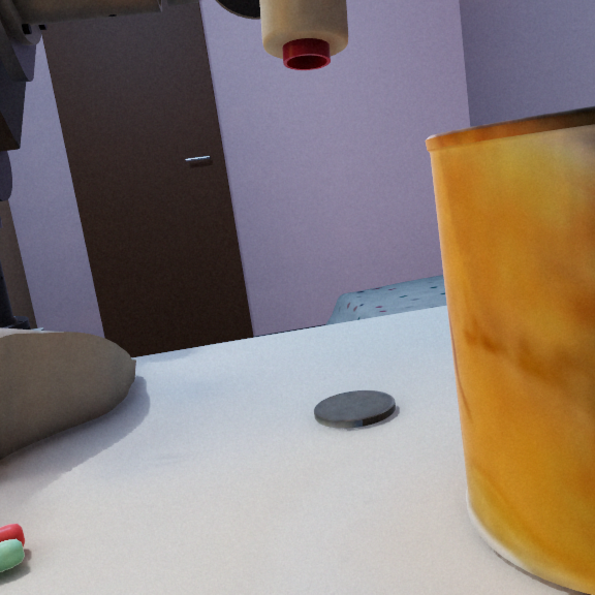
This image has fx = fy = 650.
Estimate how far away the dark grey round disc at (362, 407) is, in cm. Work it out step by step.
Real span ≈ 4.1 cm
Endpoints: (314, 412), (395, 405)
Span in the image = √((395 − 314)² + (412 − 405)²) = 81 px
Distance = focal length × real span ÷ span in the image = 650 × 4.1 ÷ 81 = 32.9 cm
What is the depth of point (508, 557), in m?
0.19
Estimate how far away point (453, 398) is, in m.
0.33
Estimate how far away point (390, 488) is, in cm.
24.8
